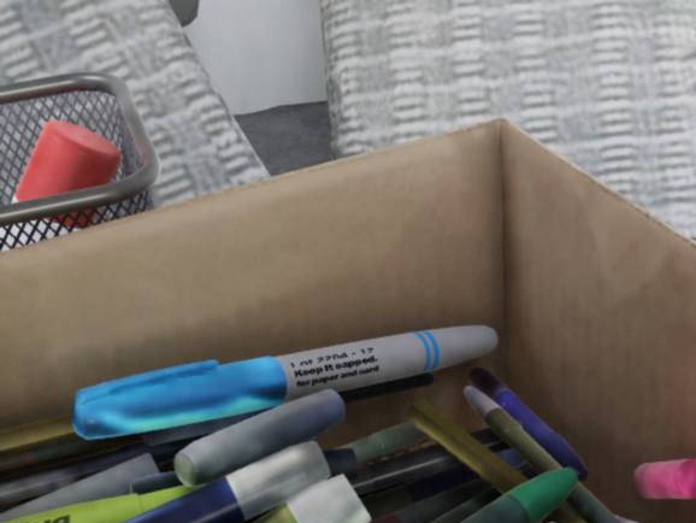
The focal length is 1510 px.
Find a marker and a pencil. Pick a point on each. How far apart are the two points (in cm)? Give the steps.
Marker: at (342, 362), depth: about 42.2 cm
Pencil: at (477, 459), depth: about 40.7 cm
Offset across the image: about 4.6 cm
Depth offset = 42.2 - 40.7 = 1.5 cm
Total distance = sqrt(offset across the image^2 + depth offset^2) = sqrt(4.6^2 + 1.5^2) = 4.8 cm
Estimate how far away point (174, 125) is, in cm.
143.3
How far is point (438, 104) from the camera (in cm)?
162.8
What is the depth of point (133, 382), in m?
0.38
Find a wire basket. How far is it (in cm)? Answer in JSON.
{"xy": [142, 159], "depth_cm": 43.7}
